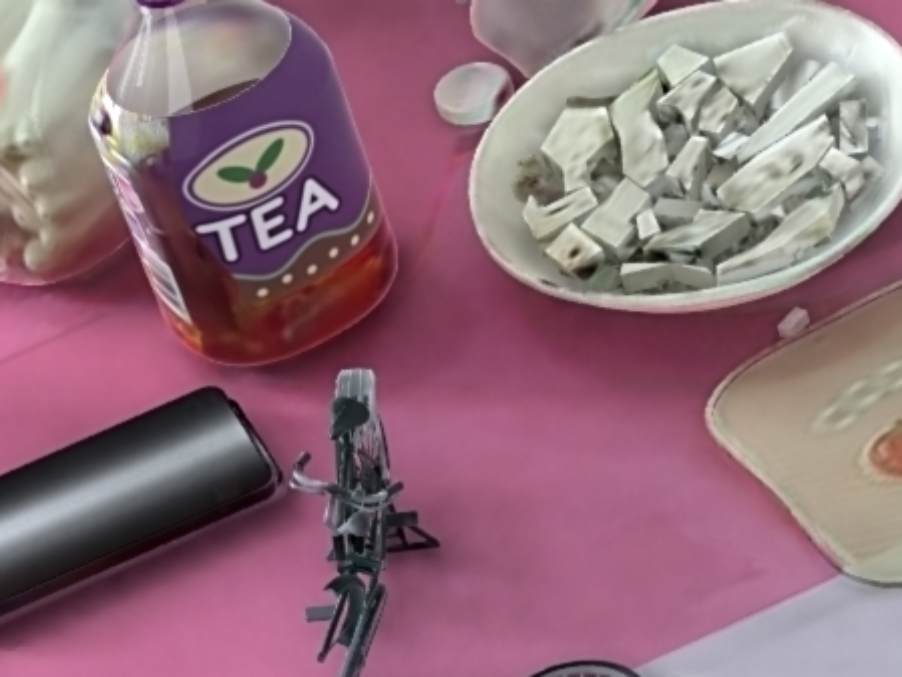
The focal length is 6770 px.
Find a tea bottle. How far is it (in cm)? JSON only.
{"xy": [266, 250], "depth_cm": 293.9}
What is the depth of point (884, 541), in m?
2.833
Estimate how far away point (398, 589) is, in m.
2.875
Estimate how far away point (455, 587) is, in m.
2.868
